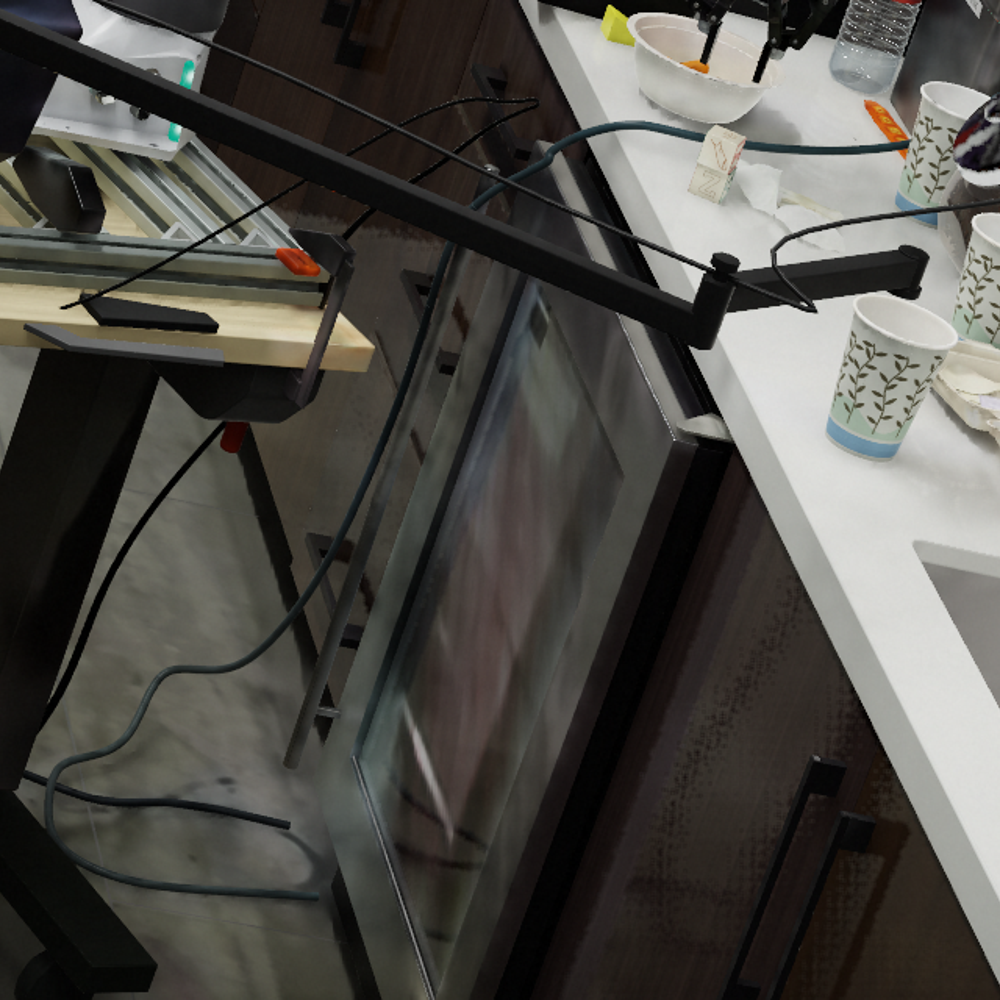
Query: Tell me the distance from the viewpoint to the fridge door at 488,814. In m, please. Reply in plain English.
Result: The distance between the lens and the fridge door at 488,814 is 4.81 m.
Query: Tell me the distance from the viewpoint to the paper cup at 867,378. In m, please. Reply in plain English.
Result: The distance between the lens and the paper cup at 867,378 is 4.43 m.
Query: Does the paper cup at 867,378 surpass 0.06 m in width? True or false?
Result: true
Query: Length of the paper cup at 867,378 (longest side)? In m, please. Reply in plain English.
Result: In real life, the paper cup at 867,378 is about 0.13 m long.
